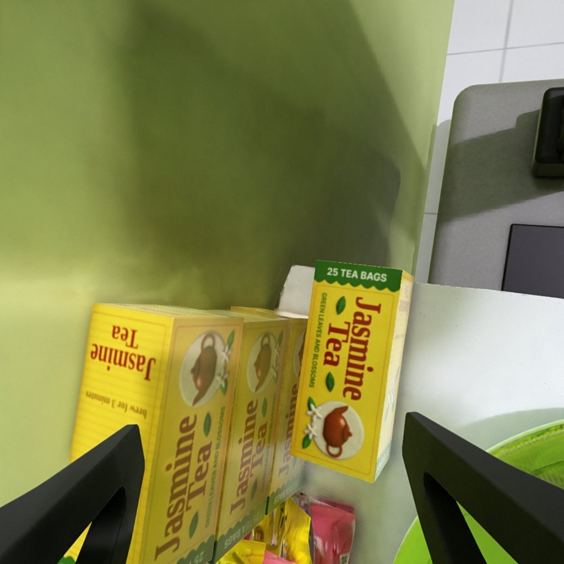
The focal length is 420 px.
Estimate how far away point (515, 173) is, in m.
0.798
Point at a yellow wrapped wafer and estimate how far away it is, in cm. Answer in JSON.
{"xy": [301, 533], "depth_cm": 31.5}
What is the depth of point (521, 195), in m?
0.791
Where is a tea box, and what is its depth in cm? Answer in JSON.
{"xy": [352, 378], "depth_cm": 28.1}
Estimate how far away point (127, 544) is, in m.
0.096
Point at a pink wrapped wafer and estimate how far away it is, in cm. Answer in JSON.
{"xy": [333, 530], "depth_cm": 31.7}
